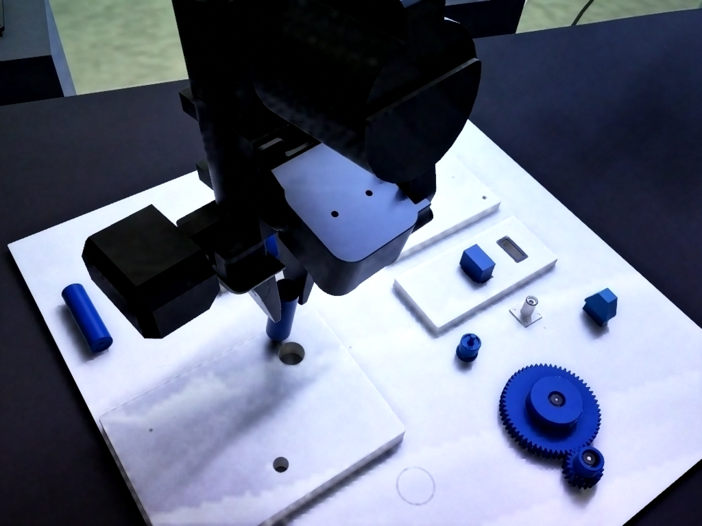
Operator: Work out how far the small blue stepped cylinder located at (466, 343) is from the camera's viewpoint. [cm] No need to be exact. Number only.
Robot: 46
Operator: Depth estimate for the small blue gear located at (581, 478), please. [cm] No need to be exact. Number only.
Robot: 41
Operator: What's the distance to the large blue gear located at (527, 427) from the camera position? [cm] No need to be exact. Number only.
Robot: 43
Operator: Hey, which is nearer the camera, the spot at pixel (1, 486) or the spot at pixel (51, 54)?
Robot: spot at pixel (1, 486)
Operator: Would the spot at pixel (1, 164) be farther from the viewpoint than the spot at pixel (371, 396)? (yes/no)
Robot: Yes
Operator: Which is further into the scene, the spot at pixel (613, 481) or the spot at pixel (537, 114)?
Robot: spot at pixel (537, 114)
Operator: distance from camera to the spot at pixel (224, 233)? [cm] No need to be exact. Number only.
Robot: 34
